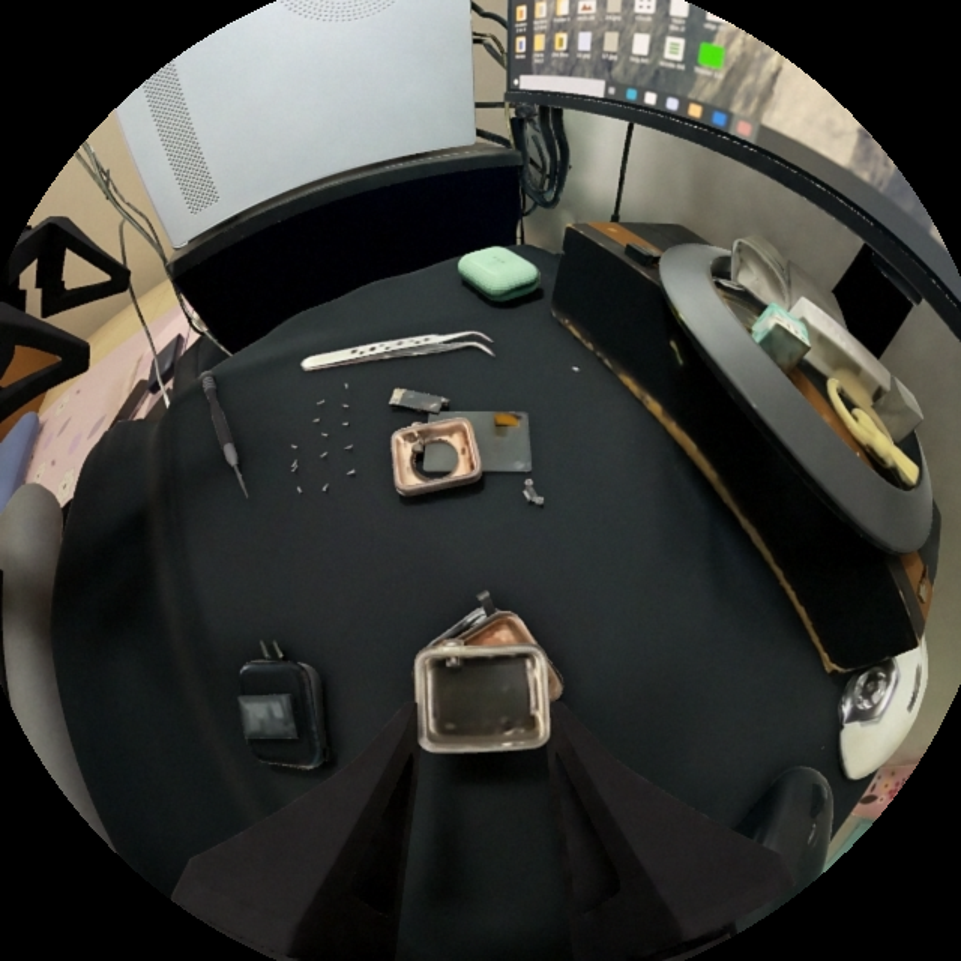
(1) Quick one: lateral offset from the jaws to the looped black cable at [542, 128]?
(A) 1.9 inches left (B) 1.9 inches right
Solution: B
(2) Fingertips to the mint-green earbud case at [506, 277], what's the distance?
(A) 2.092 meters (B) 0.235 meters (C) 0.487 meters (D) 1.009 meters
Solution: B
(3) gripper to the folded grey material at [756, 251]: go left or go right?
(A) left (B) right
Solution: B
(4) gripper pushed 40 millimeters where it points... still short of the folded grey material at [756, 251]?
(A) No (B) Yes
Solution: B
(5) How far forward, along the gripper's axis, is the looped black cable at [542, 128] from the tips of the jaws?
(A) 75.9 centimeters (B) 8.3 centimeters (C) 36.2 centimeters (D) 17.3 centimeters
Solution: D
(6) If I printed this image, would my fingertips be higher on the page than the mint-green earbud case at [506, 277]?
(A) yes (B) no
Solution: B
